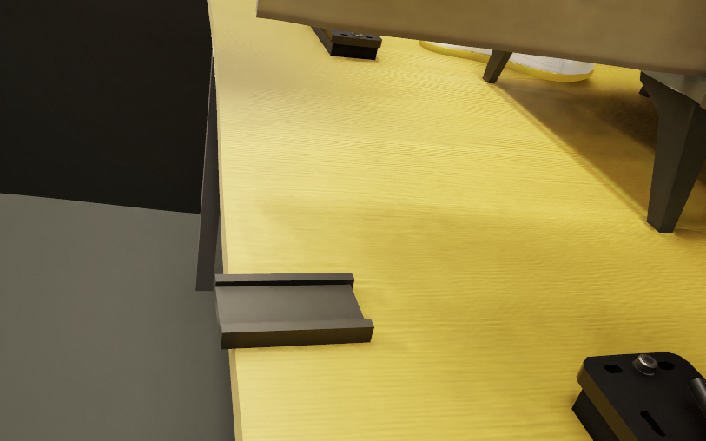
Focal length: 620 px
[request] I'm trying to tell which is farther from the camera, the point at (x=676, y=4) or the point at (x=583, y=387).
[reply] point at (x=676, y=4)
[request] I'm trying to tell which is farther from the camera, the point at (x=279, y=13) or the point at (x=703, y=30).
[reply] point at (x=703, y=30)
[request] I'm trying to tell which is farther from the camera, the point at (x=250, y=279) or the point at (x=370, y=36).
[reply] point at (x=370, y=36)
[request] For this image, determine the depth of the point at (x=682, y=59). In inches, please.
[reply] 18.6
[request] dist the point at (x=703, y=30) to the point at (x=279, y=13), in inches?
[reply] 12.3
